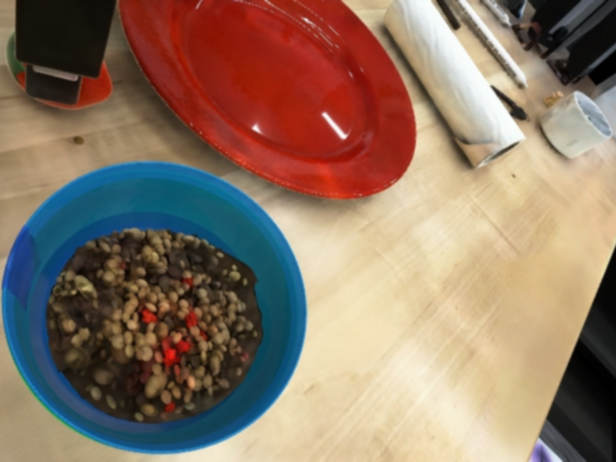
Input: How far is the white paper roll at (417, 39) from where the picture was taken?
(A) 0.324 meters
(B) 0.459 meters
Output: B
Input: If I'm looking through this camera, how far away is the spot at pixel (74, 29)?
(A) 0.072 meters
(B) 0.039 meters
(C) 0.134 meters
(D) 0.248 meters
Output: C
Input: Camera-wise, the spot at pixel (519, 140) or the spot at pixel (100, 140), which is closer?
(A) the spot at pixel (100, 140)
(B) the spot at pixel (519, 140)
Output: A
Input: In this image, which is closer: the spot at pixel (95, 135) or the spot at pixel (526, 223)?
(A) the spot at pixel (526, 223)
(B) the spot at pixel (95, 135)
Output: B
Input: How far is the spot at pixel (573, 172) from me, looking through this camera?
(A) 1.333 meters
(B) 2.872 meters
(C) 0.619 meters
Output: C
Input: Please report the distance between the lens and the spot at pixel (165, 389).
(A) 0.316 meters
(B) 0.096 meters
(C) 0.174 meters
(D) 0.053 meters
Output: C
